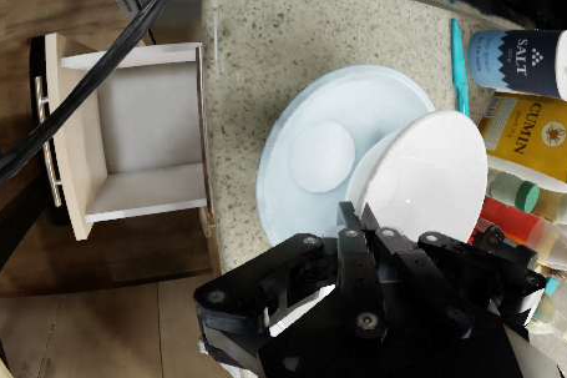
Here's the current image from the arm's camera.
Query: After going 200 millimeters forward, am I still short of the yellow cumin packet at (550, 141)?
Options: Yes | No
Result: No
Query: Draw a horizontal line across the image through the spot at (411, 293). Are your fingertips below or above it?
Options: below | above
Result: above
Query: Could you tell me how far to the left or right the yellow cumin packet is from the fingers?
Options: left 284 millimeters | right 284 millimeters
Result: right 284 millimeters
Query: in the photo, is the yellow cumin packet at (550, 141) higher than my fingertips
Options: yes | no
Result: yes
